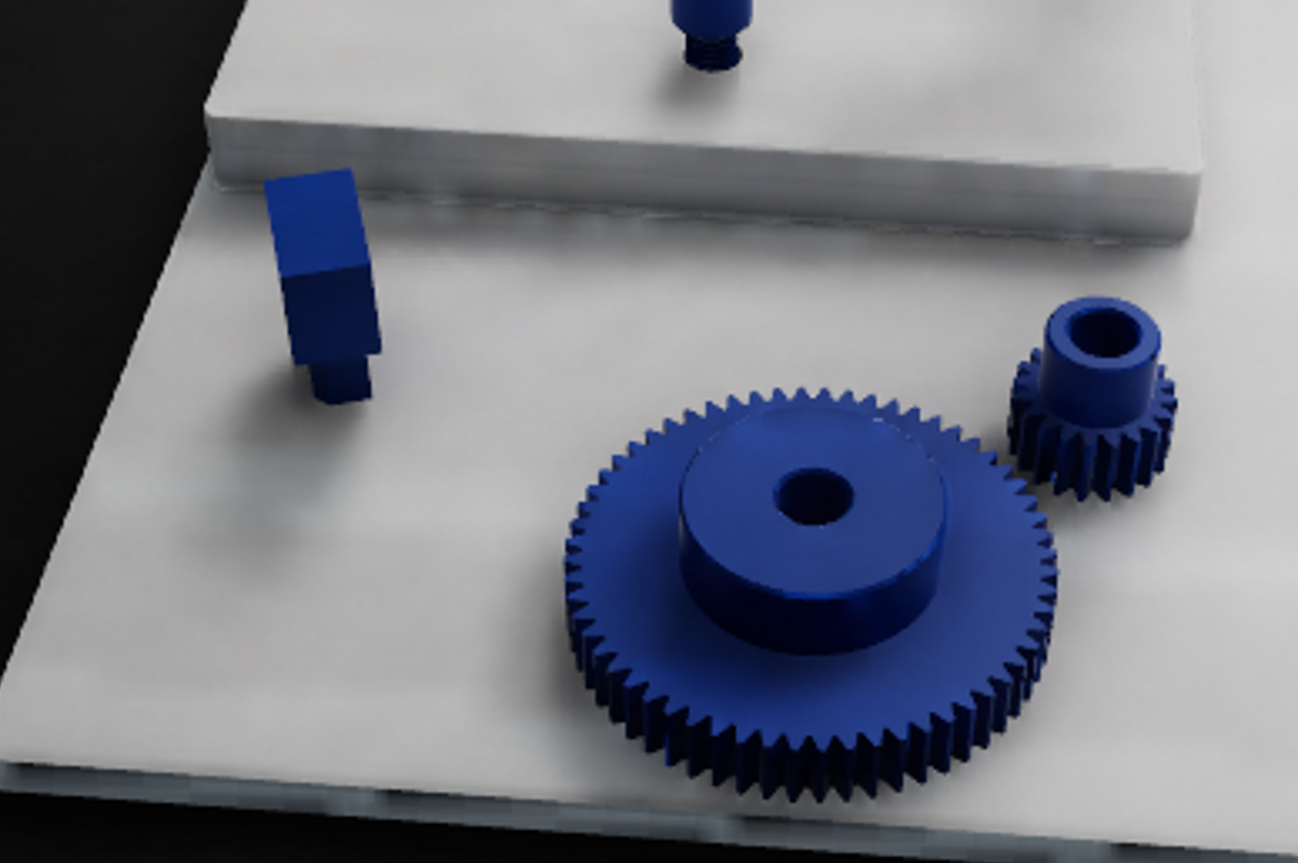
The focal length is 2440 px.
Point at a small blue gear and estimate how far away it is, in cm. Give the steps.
Position in the image: (1119, 433)
Endpoints: (1092, 297), (1092, 490)
Size in pixels = 490 - 297 = 193 px
Real size ≈ 2.6 cm
Depth = focal length * real size / size in pixels = 2440 * 2.6 / 193 = 32.9 cm
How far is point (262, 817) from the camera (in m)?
0.298
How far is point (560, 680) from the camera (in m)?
0.306
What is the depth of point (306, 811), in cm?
29.8
